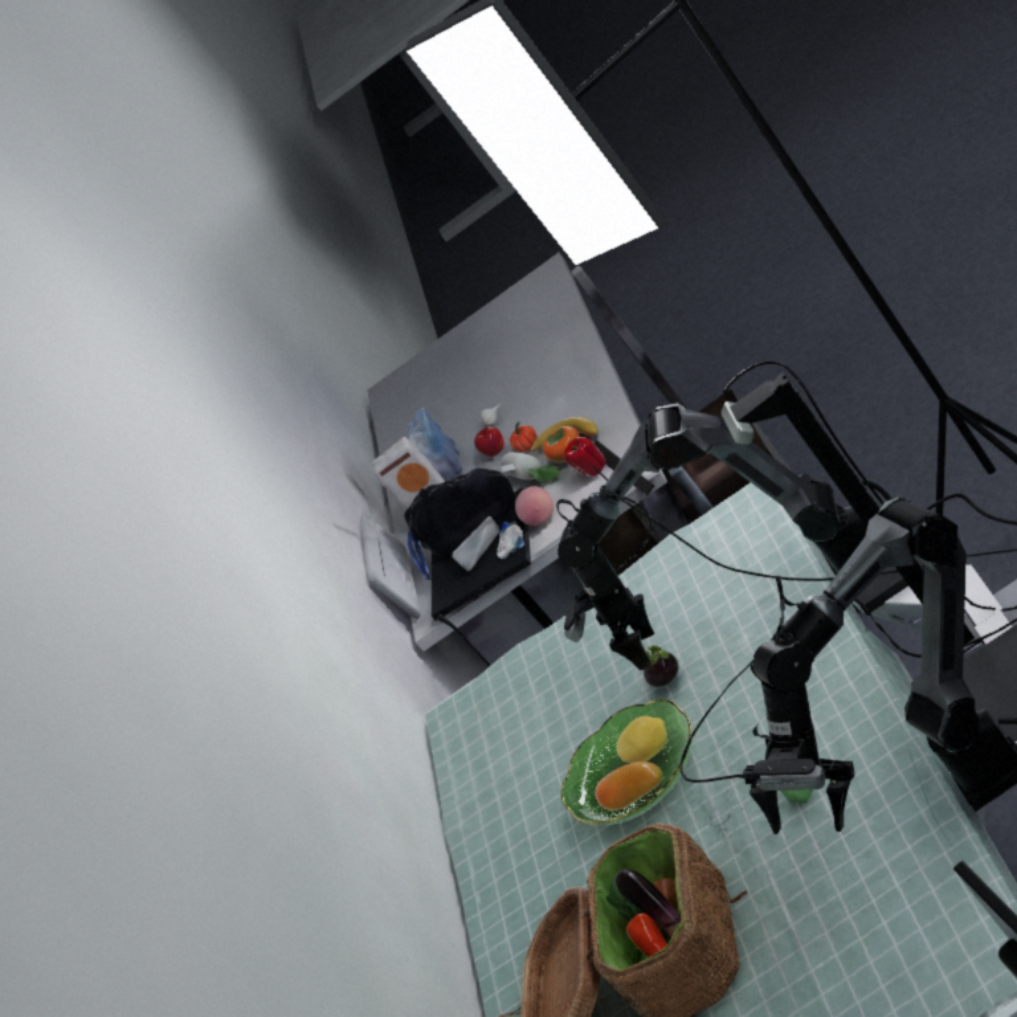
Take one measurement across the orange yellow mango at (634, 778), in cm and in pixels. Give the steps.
Real size ≈ 11.1 cm
Edges: (598, 803), (655, 765)
Size in pixels = √((655 − 598)² + (803 − 765)²) = 69 px
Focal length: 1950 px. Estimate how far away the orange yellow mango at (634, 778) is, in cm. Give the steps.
Distance from the camera = focal length × real size ÷ size in pixels = 1950 × 11.1 ÷ 69 = 313.7 cm
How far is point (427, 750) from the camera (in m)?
3.59
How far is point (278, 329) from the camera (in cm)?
463.2
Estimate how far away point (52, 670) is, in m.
2.42
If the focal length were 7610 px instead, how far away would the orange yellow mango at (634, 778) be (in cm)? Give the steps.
Distance from the camera = focal length × real size ÷ size in pixels = 7610 × 11.1 ÷ 69 = 1224.2 cm
